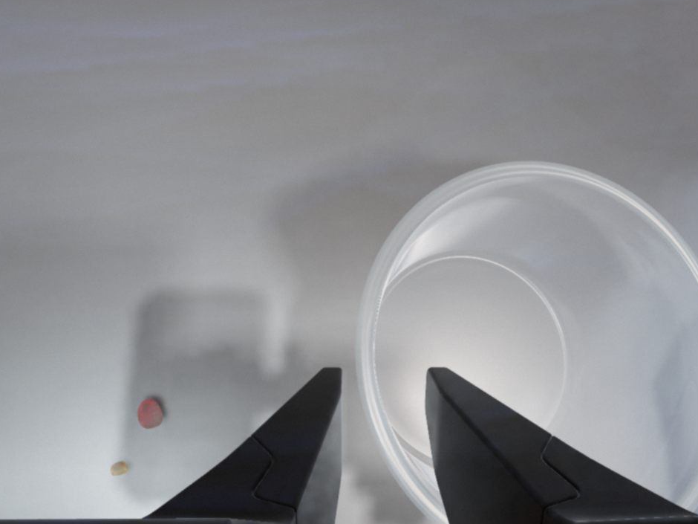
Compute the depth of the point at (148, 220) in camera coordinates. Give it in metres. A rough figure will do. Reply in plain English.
It's about 0.18 m away.

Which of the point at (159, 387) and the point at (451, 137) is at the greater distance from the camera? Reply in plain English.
It's the point at (451, 137).

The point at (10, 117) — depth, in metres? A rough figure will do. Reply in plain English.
That's 0.19 m.

